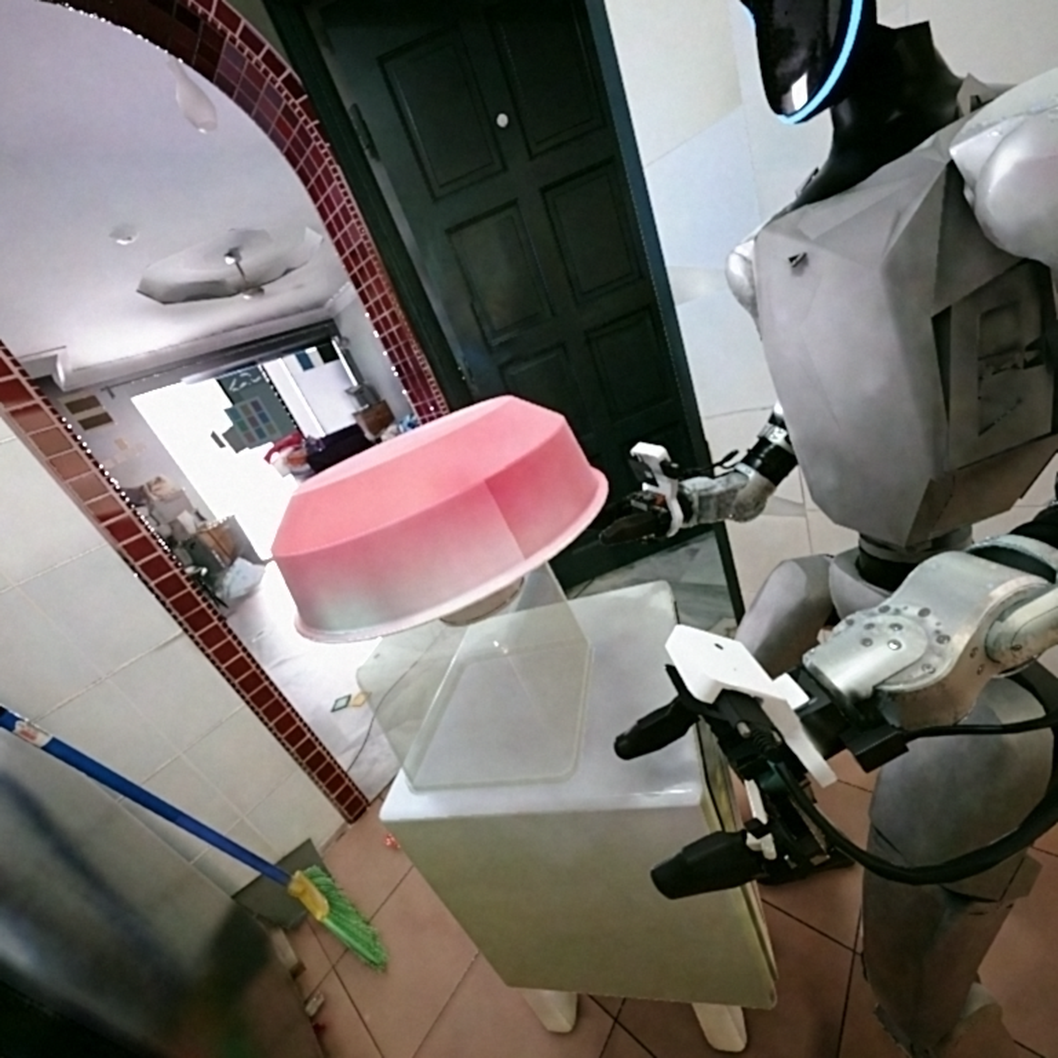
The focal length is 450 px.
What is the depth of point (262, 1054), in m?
0.685
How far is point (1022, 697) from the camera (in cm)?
34.9
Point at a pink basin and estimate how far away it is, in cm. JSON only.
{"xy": [407, 525], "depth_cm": 25.7}
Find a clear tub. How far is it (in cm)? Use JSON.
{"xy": [520, 710], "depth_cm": 35.1}
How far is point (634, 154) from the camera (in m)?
0.850
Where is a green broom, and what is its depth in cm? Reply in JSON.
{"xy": [360, 937], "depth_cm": 96.8}
